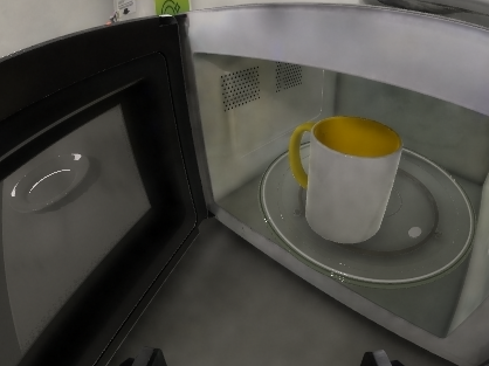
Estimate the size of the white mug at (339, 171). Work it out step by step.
Physical size ≈ 12.1 cm
Edge pixels: (323, 237), (353, 117)
Apparent size = √((353 − 323)² + (237 − 117)²) = 124 px
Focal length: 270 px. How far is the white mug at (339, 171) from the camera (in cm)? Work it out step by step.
Depth = focal length × physical size / apparent size = 270 × 12.1 / 124 = 26.3 cm
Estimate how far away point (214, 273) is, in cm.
27.8
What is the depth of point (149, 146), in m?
0.233
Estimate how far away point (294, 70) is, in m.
0.336
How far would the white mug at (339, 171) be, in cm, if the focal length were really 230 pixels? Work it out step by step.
Depth = focal length × physical size / apparent size = 230 × 12.1 / 124 = 22.4 cm
